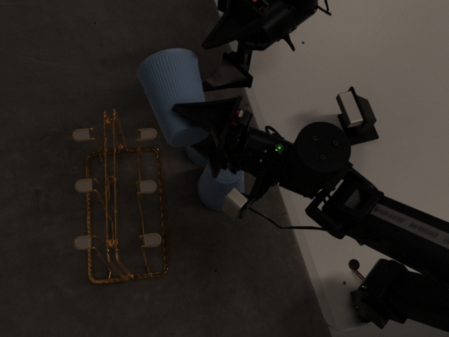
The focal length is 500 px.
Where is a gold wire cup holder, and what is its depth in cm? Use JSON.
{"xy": [79, 240], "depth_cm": 69.3}
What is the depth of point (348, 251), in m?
0.86
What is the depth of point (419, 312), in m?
0.64
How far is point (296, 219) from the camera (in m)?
0.88
